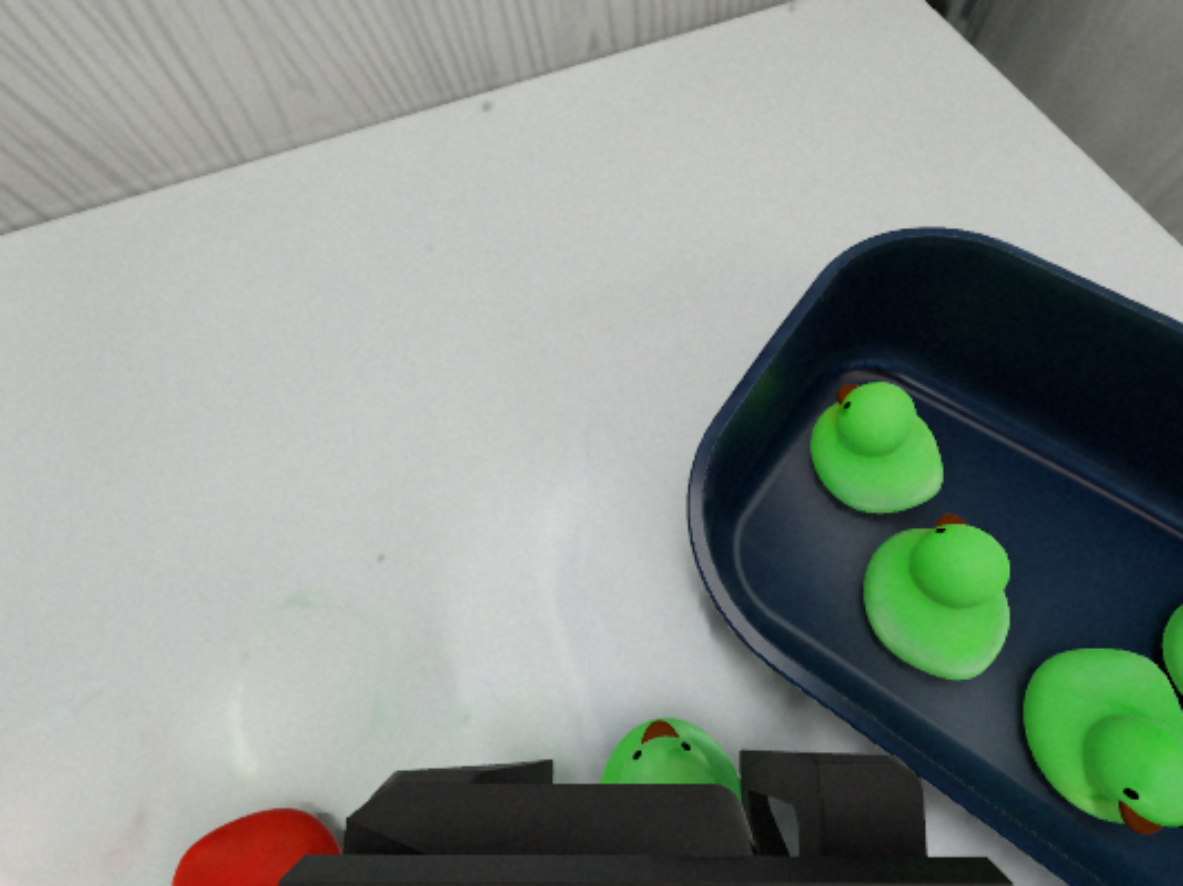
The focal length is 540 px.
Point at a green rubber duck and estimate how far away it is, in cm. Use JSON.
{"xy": [1101, 720], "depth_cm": 16.6}
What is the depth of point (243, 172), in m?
0.30
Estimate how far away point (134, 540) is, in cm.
21.7
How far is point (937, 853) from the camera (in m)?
0.18
